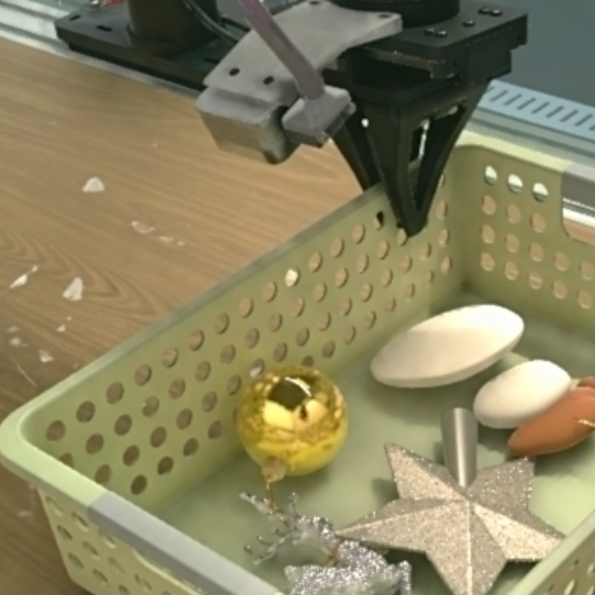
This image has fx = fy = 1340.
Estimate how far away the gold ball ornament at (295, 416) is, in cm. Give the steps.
Real size ≈ 4.7 cm
Endpoints: (250, 456), (334, 384)
Size in the image = √((334 − 250)² + (456 − 384)²) = 111 px
Distance = focal length × real size / size in the image = 1340 × 4.7 / 111 = 56.7 cm
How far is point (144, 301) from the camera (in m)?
0.718
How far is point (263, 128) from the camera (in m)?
0.535
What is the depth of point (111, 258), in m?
0.754
